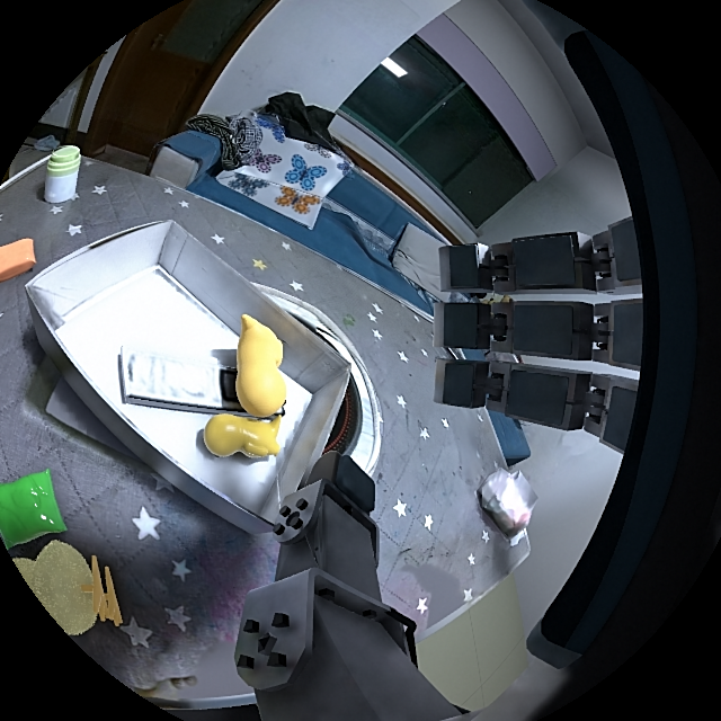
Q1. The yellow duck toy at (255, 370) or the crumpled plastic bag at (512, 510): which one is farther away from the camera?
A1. The crumpled plastic bag

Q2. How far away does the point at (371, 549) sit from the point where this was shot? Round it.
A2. About 8 centimeters

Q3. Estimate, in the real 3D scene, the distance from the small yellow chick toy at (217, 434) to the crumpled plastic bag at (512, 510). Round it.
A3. About 47 centimeters

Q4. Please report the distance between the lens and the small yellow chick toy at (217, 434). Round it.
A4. About 20 centimeters

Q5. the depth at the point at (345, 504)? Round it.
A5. About 9 centimeters

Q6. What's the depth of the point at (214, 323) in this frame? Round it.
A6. About 29 centimeters

